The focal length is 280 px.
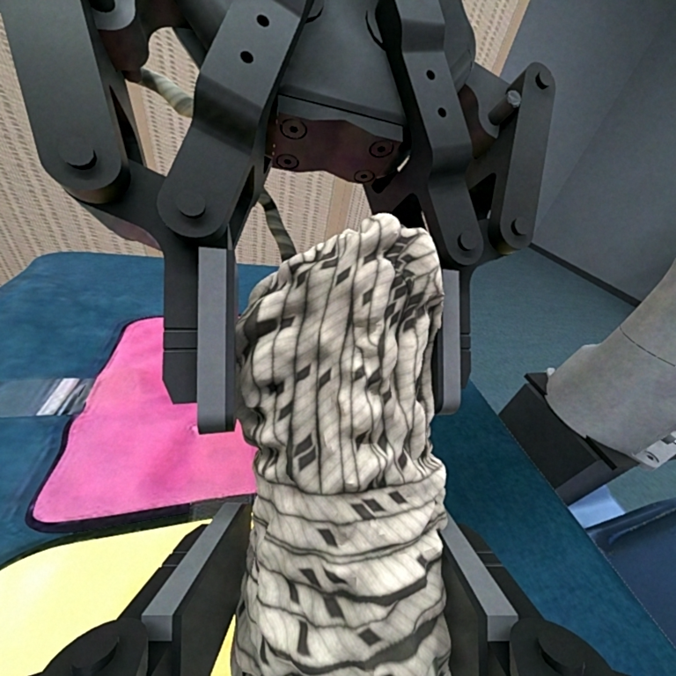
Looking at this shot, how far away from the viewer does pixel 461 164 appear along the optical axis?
0.233 feet

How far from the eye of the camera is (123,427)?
29.4cm

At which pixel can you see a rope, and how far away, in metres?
(343, 507), 0.058 metres

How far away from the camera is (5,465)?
0.251 m

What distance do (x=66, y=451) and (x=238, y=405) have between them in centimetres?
32.0

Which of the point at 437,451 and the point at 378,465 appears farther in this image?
the point at 437,451

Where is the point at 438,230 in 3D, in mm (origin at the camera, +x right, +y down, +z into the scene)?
(26, -27, 72)

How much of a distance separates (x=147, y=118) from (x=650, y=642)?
125.0 cm

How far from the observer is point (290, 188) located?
1023mm

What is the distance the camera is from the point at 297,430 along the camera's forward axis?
0.061m

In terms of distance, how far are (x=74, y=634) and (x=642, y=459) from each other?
0.620m

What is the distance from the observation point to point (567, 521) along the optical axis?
1.017 ft

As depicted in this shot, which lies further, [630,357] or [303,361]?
[630,357]

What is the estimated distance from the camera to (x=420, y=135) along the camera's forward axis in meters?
0.068

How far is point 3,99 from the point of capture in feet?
2.188

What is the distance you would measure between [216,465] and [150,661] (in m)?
0.268

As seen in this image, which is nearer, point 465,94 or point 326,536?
point 326,536

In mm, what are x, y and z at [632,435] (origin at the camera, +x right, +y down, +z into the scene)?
(396, 131, 382)
